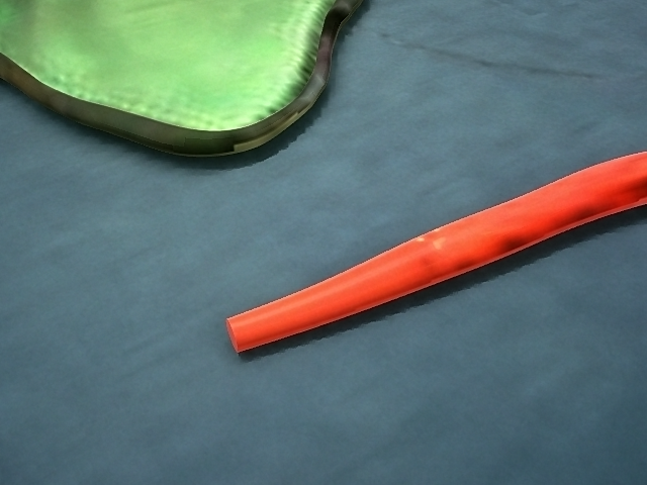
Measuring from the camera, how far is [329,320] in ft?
0.58

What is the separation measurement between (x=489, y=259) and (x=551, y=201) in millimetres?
23

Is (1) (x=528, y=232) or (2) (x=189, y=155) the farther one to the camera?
(2) (x=189, y=155)

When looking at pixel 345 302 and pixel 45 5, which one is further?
pixel 45 5

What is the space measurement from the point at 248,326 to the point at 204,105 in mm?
87

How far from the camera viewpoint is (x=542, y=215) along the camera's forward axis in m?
0.19

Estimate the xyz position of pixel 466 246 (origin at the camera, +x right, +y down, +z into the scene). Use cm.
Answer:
(3.5, 0.1, 18.5)

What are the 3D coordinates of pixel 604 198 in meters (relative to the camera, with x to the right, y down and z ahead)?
(0.073, -0.012, 0.198)

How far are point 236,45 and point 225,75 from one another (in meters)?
0.02

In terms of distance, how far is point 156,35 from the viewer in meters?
0.26

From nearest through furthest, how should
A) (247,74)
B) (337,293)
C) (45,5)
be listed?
(337,293), (247,74), (45,5)

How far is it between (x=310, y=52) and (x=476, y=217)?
9.5 cm

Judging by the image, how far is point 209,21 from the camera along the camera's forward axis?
26.4 cm

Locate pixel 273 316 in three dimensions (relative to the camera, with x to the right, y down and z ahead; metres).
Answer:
(-0.011, 0.017, 0.171)

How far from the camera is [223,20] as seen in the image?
0.27 metres

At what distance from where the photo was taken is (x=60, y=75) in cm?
24.2

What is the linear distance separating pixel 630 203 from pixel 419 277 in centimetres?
6.6

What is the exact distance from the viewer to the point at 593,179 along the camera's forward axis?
199 millimetres

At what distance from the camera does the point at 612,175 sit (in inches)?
7.89

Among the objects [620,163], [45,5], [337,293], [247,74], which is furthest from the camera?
[45,5]

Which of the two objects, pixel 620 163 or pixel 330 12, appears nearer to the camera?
pixel 620 163

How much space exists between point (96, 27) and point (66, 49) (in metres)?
0.02

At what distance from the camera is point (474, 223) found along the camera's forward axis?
189 mm
